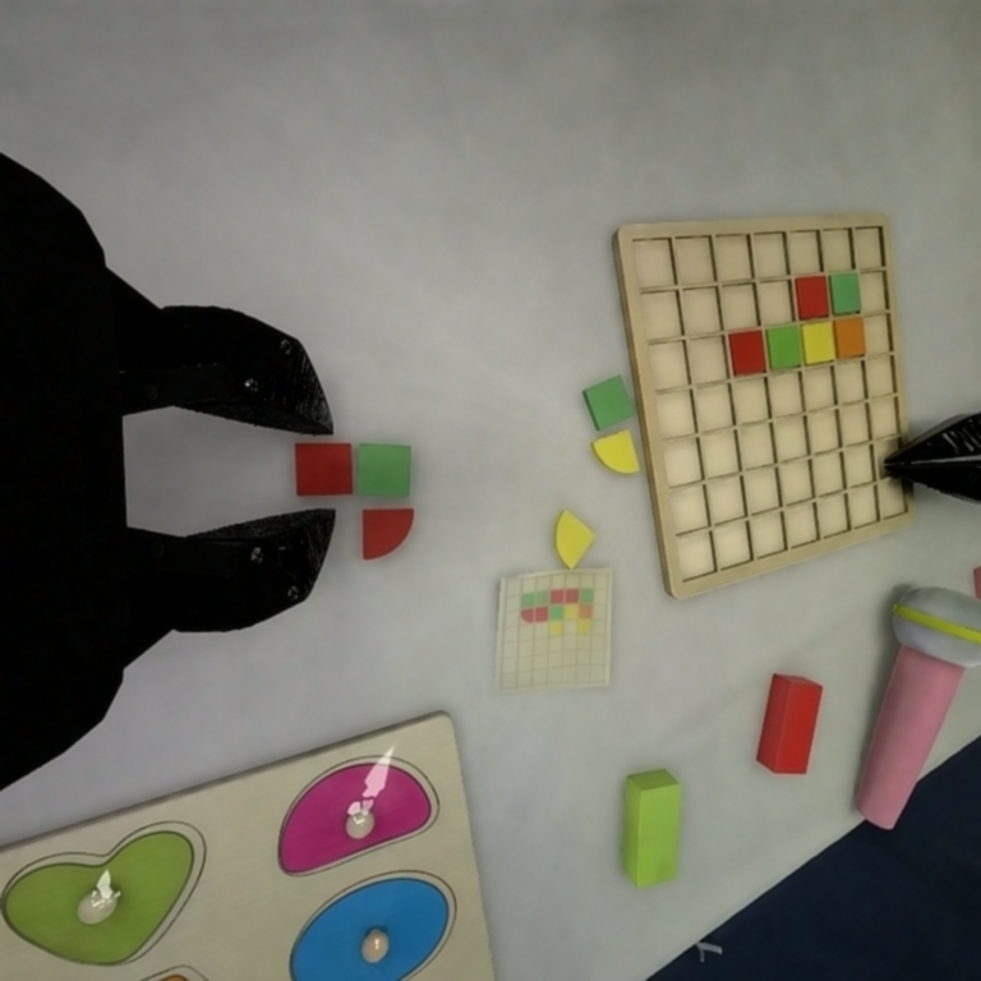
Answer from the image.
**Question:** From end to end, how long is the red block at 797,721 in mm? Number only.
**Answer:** 62

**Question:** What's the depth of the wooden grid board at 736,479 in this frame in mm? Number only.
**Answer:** 278

